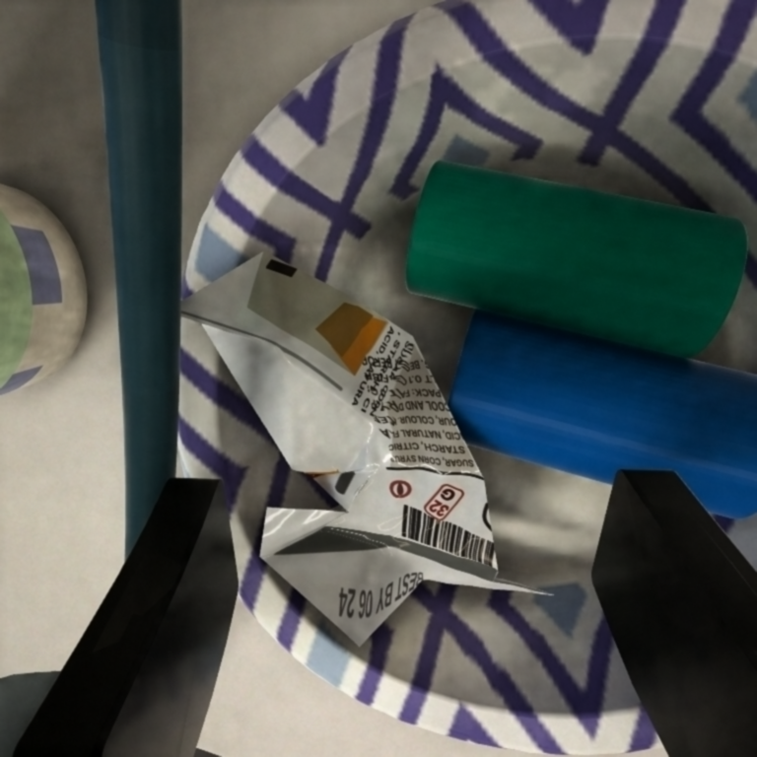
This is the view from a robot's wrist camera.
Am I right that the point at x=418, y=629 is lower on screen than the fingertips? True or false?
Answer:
true
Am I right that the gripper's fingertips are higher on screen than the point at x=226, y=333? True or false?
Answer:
false
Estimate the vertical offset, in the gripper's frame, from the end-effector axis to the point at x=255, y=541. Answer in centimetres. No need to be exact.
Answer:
down 3 cm
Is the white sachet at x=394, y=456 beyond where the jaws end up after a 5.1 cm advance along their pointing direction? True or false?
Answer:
false
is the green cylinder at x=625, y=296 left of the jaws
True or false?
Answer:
false
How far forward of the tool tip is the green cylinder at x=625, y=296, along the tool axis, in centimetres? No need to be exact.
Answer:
3 cm
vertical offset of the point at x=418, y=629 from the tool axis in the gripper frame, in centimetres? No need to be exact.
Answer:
down 5 cm
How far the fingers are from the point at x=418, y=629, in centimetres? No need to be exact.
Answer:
6 cm
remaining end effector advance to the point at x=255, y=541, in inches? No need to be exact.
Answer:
1 in
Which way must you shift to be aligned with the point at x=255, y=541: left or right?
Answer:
left
